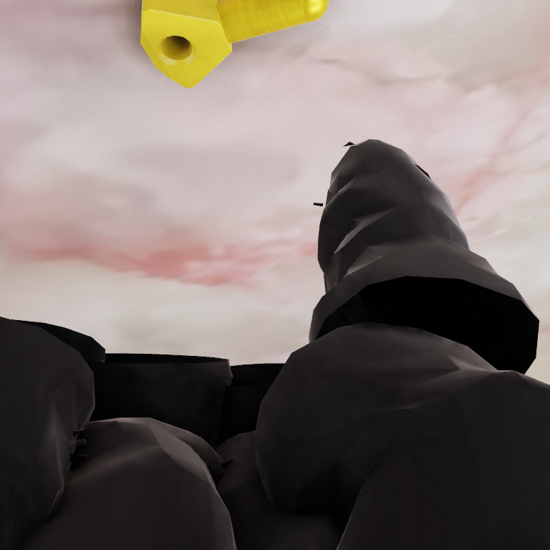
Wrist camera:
The surface at x=266, y=258 to the surface at x=205, y=450, how far? Tell me briefly. Answer: About 16.7 centimetres apart.
Please determine how far apart the surface at x=228, y=107 and the surface at x=39, y=203 are. Tell me briefly. Answer: 7.4 centimetres
What's the difference between how far the surface at x=39, y=203 is and how far the surface at x=205, y=450 is from the camera? Tell me briefly. Answer: Approximately 12.6 centimetres.
Which is closer: the surface at x=57, y=369, the surface at x=266, y=258? Tell me briefly. Answer: Should be the surface at x=57, y=369.
How far off is the surface at x=302, y=142 from whoever took this picture? Tell me briefly. Answer: I'd say 17.2 centimetres.
Say whether the surface at x=228, y=107 is located less than 7.6 centimetres from the camera that shot this. Answer yes or no. Answer: No
what depth is the surface at x=314, y=8 at
Tell me briefly. Answer: 12.1 centimetres or so.
